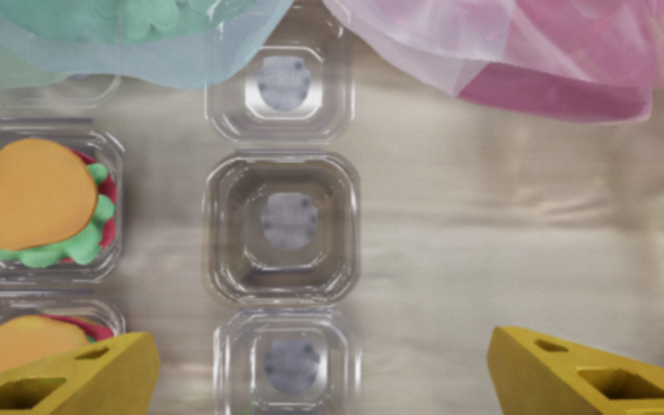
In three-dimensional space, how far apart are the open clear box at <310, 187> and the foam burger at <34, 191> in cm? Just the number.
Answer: 13.6
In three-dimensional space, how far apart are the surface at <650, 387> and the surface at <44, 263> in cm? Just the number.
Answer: 23.7
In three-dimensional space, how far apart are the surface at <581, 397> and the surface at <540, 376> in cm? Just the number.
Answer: 1.2
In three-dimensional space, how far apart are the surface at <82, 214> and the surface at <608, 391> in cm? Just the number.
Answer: 21.2
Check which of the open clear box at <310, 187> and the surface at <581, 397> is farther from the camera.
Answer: open clear box at <310, 187>
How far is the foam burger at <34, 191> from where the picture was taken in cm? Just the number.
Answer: 17.7
